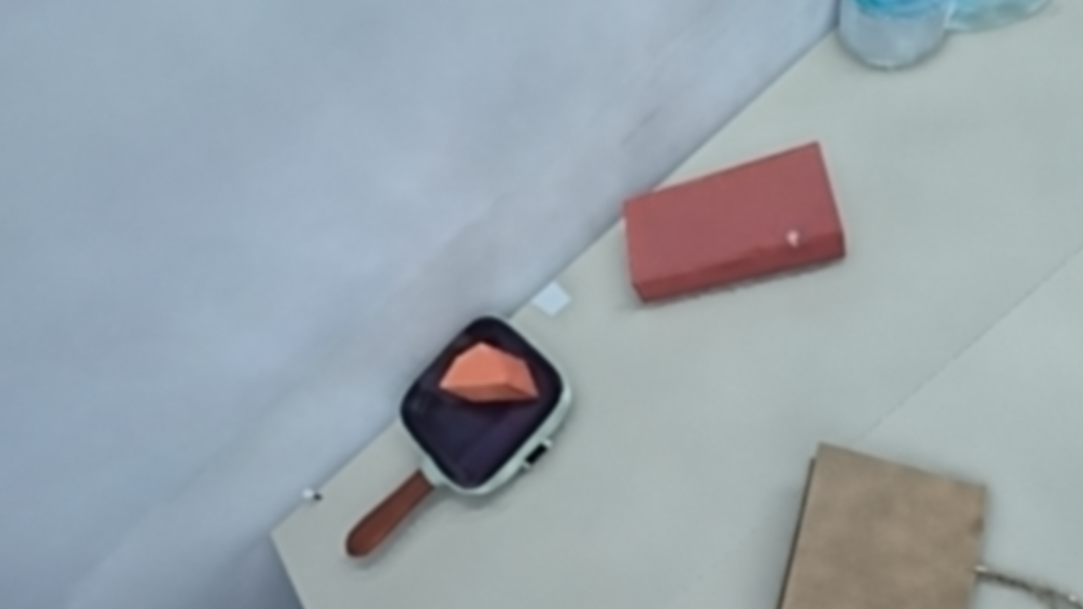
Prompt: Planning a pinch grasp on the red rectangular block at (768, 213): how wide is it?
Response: 132 mm, roughly.

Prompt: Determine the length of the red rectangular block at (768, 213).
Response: 230 mm, roughly.

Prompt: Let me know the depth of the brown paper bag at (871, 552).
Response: 616 mm.

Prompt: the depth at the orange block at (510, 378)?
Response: Somewhere near 802 mm.

